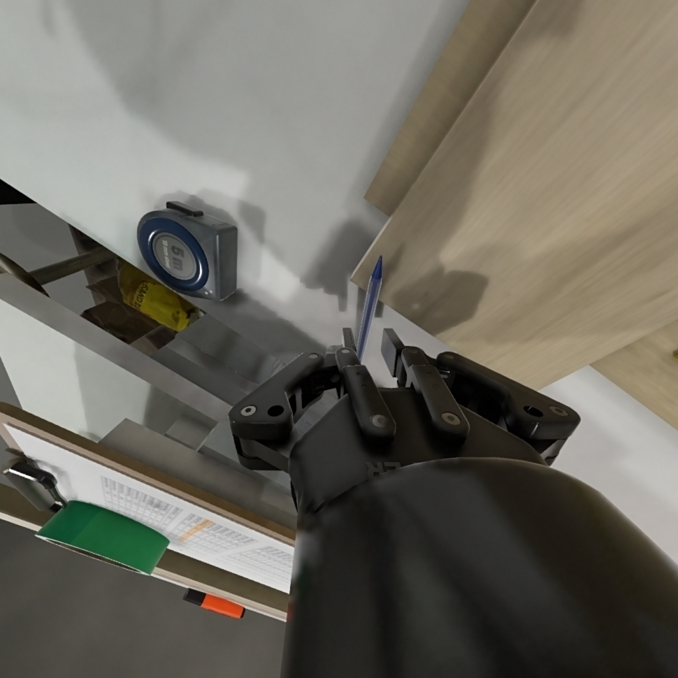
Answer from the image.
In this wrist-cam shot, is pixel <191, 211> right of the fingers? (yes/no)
no

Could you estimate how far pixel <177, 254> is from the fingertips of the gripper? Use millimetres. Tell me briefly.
The separation between the fingertips and pixel <177, 254> measures 160 millimetres.

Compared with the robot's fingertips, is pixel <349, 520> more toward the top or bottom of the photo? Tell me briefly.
Pixel <349, 520> is nearer the bottom of the photo than the robot's fingertips.

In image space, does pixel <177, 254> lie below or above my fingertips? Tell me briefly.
In the picture, pixel <177, 254> is above the fingertips.

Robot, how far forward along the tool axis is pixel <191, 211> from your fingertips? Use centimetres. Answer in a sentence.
In the gripper's forward direction, the gap from the tips to pixel <191, 211> measures 2.7 centimetres.

